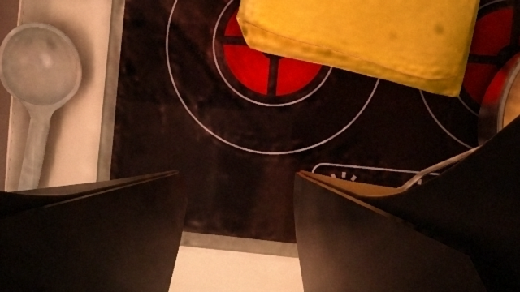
- Left or right: which way must the jaws travel to line up with the spoon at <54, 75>?
A) left
B) right
- A
- How far must the arm move sideways so the gripper is aligned with the spot at <408, 59>?
A) right 75 millimeters
B) left 75 millimeters
- A
- what's the forward distance to the spoon from the fingertips along the gripper's axis
A) 100 millimeters
B) 174 millimeters
- A
- Tell me the sideways offset of the spot at <396, 42> relative to the end effector.
A) left 69 millimeters
B) right 69 millimeters
- B
